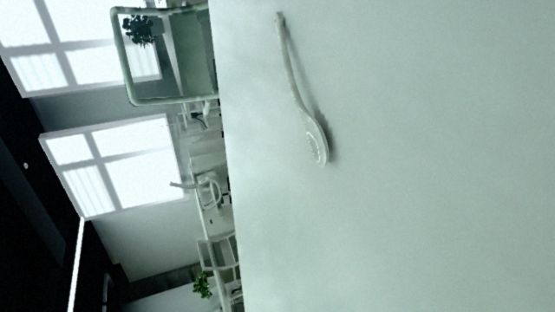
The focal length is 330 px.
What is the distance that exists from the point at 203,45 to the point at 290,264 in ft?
4.490

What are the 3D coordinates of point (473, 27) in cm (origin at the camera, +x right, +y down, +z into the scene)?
(6.1, -4.0, 10.2)

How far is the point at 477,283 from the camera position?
0.122 metres

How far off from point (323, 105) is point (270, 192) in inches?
8.26

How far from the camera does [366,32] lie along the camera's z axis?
0.504 ft

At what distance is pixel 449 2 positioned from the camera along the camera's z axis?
0.108 m

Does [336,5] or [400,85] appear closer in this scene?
[400,85]

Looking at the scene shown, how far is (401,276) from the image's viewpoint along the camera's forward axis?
0.168m

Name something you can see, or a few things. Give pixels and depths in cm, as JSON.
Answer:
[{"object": "white spoon", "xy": [322, 147], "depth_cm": 22.0}]

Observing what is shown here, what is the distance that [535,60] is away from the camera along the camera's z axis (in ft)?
0.286

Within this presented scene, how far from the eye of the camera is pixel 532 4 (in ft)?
0.279

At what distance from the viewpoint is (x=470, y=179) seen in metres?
0.115

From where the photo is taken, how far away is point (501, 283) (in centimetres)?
11.2

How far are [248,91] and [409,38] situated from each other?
28.5cm

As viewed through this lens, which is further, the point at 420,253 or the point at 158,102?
the point at 158,102

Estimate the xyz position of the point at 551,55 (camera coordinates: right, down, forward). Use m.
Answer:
(0.070, -0.026, 0.083)

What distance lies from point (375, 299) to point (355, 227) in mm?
45
